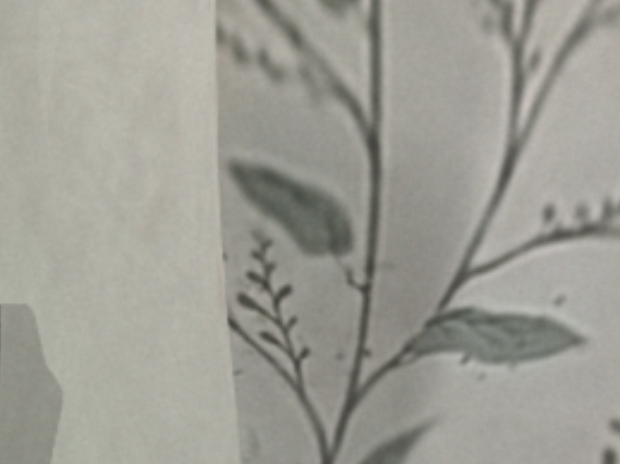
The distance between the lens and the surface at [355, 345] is 173 mm.
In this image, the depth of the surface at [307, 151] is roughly 155 mm.
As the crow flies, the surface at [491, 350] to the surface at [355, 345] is 24 mm.
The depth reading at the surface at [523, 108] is 146 mm.
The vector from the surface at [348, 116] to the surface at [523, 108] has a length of 26 mm.
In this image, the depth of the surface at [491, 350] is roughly 170 mm.
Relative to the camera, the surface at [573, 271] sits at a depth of 159 mm.
